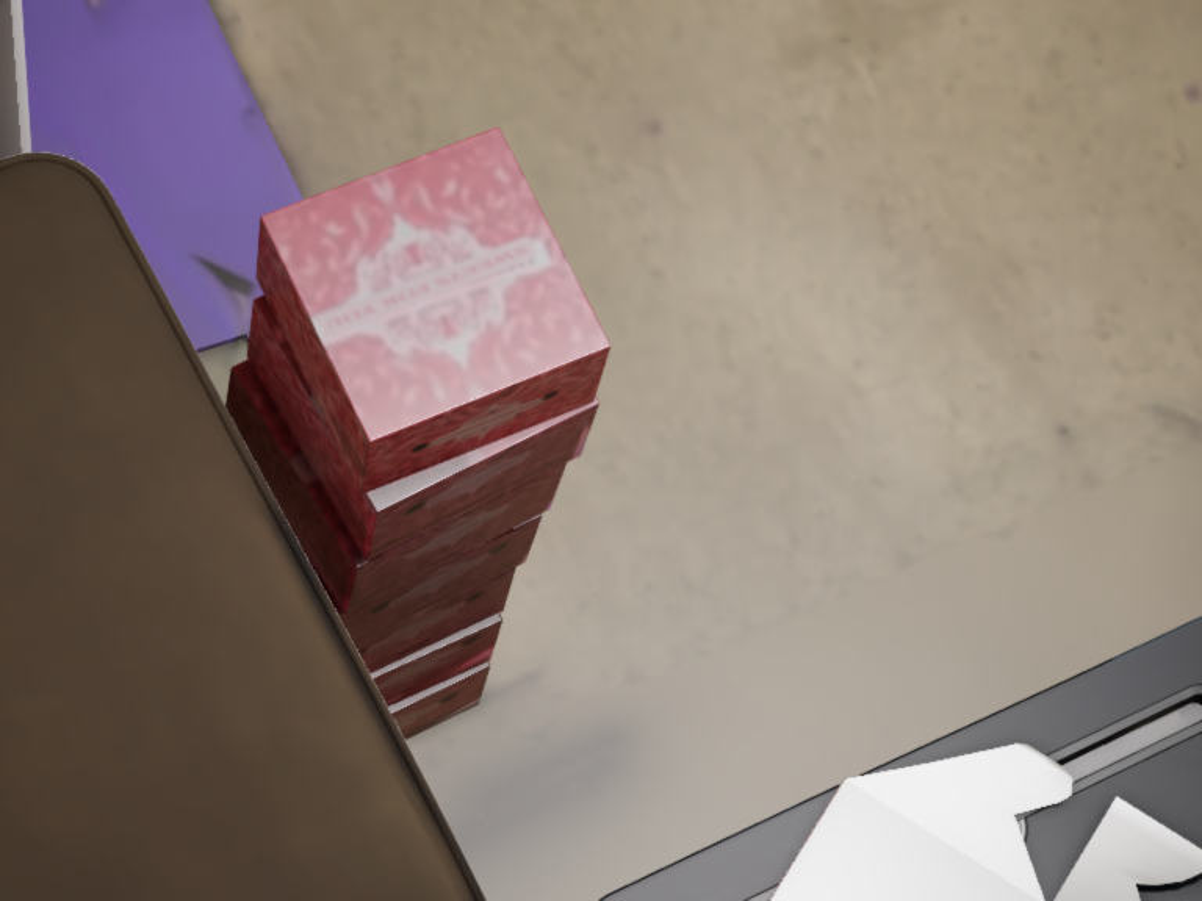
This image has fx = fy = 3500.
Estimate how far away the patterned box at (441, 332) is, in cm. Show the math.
True span ≈ 15.7 cm
Edges: (377, 172), (486, 443)
Apparent span = √((486 − 377)² + (443 − 172)²) = 292 px
Depth = focal length × true span ÷ apparent span = 3500 × 15.7 ÷ 292 = 188.2 cm
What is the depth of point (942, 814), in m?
2.082
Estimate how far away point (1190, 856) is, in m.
2.078
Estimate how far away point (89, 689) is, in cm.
179.7
